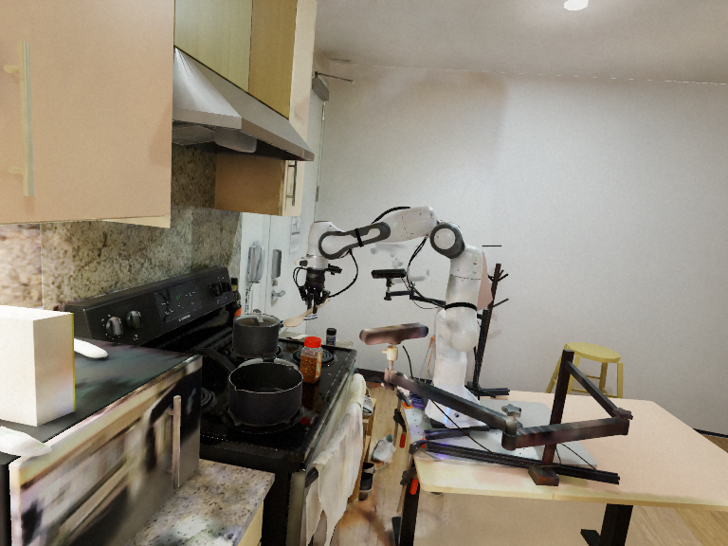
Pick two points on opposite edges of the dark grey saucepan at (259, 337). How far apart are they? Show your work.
Actual size ≈ 17.1 cm
Opposite edges: (232, 339), (278, 337)
Apparent size = √((278 - 232)² + (339 - 337)²) = 46 px
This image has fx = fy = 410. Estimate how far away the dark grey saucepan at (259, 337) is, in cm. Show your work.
Distance from the camera = focal length · actual size / apparent size = 410 · 17.1 / 46 = 152.4 cm
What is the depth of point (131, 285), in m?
1.300
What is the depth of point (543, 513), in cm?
218.9
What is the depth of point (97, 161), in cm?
72.2
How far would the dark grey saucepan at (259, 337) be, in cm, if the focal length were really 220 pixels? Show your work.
Distance from the camera = focal length · actual size / apparent size = 220 · 17.1 / 46 = 81.8 cm
